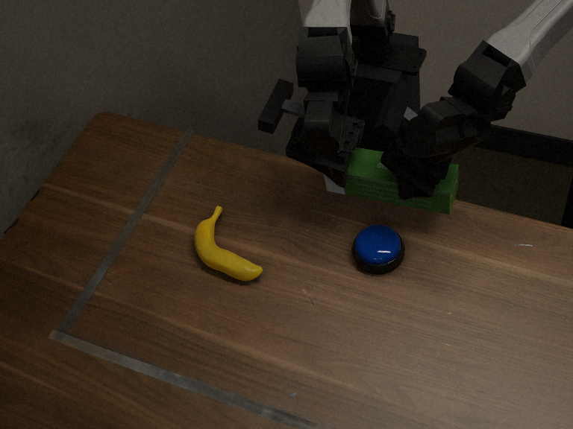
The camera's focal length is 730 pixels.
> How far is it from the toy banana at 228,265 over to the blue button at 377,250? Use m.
0.25
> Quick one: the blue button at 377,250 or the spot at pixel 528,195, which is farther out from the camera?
spot at pixel 528,195
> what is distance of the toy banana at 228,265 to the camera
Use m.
1.22
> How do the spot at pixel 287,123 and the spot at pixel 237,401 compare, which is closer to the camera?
spot at pixel 237,401
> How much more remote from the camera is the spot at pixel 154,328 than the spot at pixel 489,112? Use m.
0.24
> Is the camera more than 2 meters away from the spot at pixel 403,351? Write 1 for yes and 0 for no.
0
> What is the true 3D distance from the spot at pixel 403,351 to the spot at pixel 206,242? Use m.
0.38
